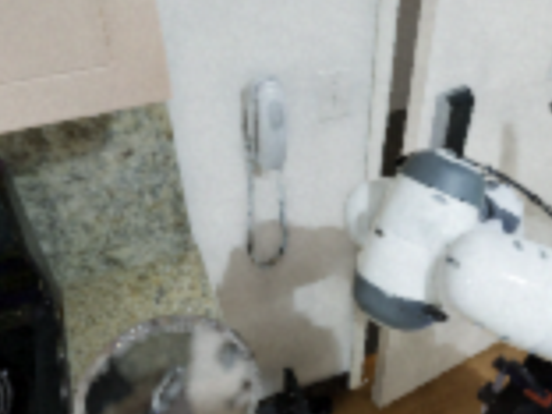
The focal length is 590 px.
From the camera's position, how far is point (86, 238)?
119.3cm

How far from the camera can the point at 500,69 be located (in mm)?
1155

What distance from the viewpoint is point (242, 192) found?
127.4 centimetres

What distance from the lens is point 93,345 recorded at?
3.775 feet

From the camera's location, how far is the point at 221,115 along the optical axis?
1.126 metres

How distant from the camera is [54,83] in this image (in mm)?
647

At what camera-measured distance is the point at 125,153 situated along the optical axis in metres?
1.091
